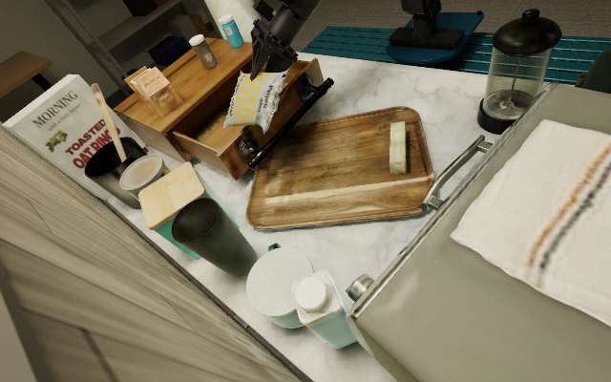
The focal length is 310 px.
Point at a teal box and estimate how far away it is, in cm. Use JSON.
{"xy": [165, 204], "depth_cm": 59.1}
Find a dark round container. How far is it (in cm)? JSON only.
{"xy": [201, 230], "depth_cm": 57.8}
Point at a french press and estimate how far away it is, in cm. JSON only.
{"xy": [531, 34], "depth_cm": 50.1}
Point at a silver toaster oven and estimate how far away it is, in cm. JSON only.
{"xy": [469, 330], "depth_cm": 26.2}
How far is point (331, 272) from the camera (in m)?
0.563
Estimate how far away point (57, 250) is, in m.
0.171
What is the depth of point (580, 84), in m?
0.452
